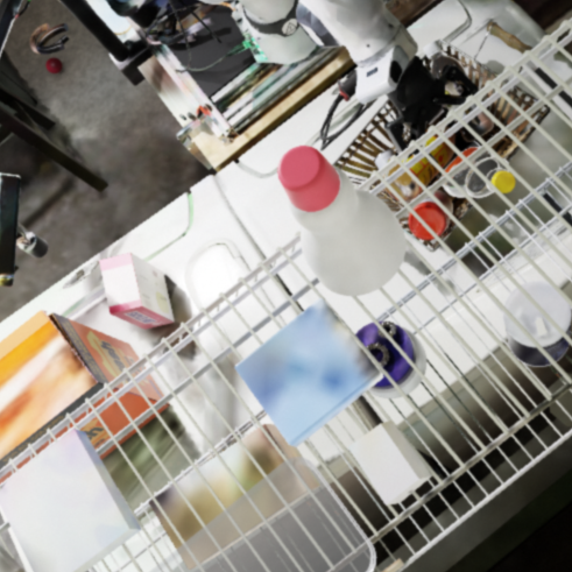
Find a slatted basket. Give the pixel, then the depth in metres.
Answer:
[374, 154], 1.681 metres

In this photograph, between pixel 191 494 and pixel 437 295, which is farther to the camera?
pixel 437 295

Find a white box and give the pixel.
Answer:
(48, 495)

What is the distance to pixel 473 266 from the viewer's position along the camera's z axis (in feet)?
5.292

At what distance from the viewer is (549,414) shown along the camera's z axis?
7.800 feet

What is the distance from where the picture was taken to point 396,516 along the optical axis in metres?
0.858

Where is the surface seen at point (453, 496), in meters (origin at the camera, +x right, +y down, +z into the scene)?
(0.446, 0.559, 2.396)

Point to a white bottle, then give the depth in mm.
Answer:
(355,239), 828 mm

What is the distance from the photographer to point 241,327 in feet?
5.574

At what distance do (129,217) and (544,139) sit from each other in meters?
1.611

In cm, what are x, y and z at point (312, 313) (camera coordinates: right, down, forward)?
(2.7, 2.8, 90.2)

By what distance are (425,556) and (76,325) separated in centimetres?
122.5

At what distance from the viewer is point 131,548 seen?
155.6 centimetres

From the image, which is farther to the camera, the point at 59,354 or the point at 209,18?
the point at 209,18

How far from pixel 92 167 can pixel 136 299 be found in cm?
149.6

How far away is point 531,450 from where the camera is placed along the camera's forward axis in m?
2.330

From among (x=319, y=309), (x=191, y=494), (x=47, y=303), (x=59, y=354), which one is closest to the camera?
(x=319, y=309)

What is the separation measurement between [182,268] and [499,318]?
63.6 cm

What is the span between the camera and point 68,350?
146.7cm

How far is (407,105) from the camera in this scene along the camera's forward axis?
1.335m
